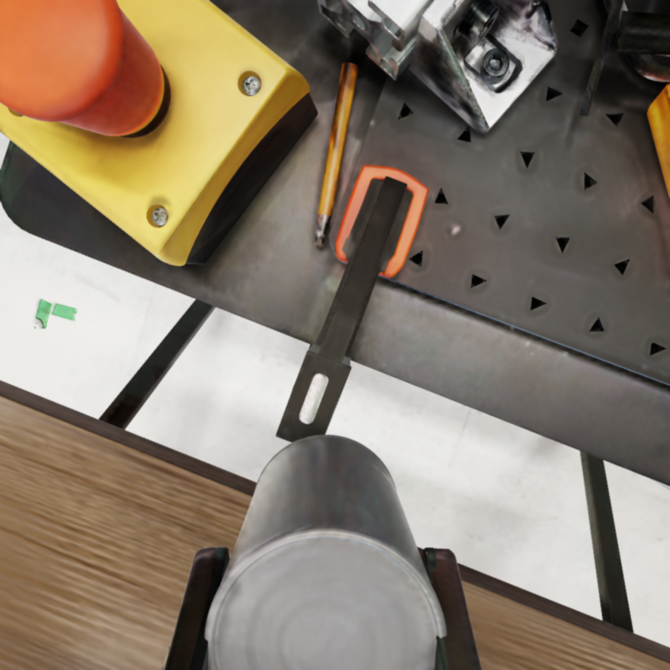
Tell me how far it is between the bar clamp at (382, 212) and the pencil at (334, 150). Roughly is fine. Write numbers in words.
Four centimetres
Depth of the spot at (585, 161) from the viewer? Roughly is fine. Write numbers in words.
Twenty centimetres
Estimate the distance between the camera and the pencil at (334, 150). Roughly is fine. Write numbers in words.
Twenty-one centimetres
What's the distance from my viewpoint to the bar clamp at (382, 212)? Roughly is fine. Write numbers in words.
Nineteen centimetres
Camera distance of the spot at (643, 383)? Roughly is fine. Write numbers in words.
Twenty-two centimetres
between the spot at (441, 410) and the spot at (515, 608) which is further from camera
The spot at (441, 410)
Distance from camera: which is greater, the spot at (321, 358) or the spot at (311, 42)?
The spot at (311, 42)
